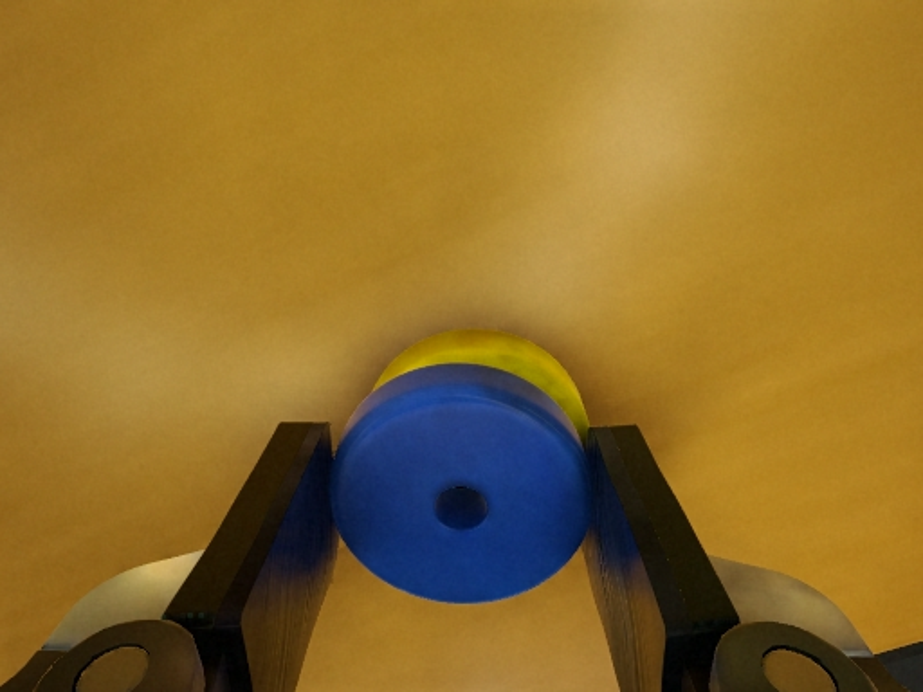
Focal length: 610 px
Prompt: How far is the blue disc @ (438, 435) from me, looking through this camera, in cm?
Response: Roughly 8.2 centimeters.

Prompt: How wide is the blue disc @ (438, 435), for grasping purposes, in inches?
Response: 1.5 inches wide.

